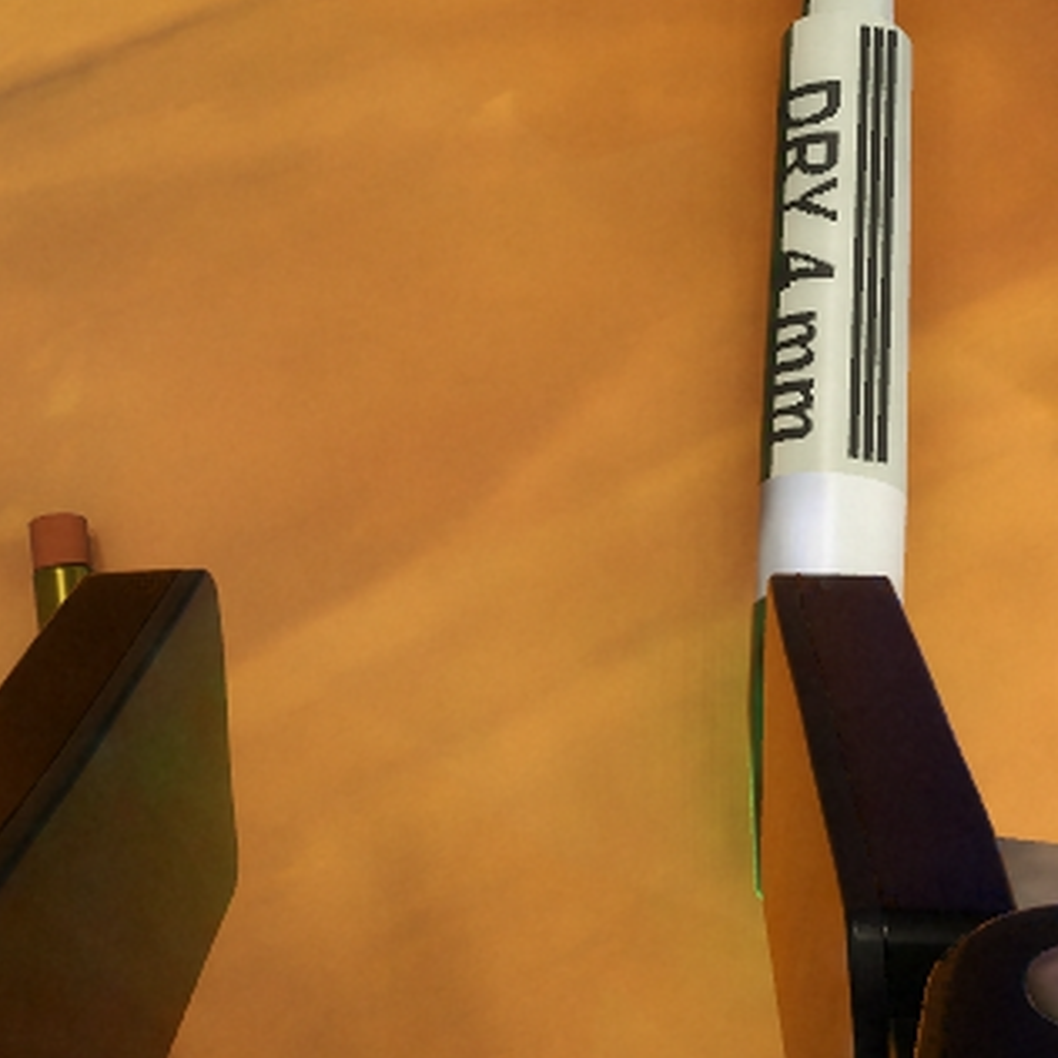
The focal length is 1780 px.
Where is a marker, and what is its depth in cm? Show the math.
Position in the image: (855, 45)
Edge pixels: (770, 263), (906, 267)
Apparent size = sqrt((906 - 770)**2 + (267 - 263)**2) = 136 px
Real size ~ 1.6 cm
Depth = focal length * real size / apparent size = 1780 * 1.6 / 136 = 20.9 cm
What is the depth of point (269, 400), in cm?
21.2
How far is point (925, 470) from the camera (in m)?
0.224
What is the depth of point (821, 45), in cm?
21.9
